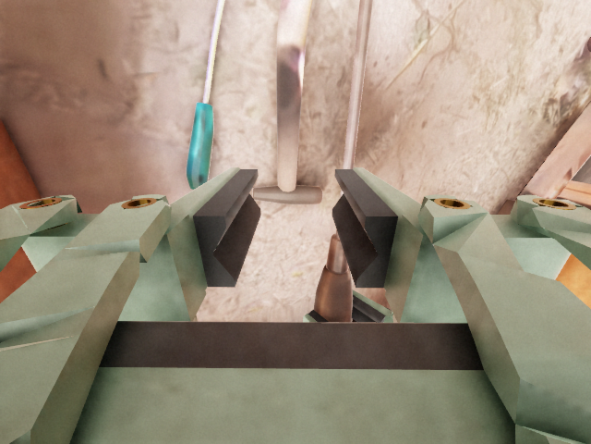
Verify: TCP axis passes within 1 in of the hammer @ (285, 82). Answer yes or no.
No

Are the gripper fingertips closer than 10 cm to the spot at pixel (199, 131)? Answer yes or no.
No

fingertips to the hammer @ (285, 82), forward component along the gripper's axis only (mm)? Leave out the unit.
177

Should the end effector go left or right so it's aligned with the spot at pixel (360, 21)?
right

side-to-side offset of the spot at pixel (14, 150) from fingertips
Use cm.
25.7 left

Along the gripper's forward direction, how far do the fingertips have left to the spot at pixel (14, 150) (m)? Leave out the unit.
0.116

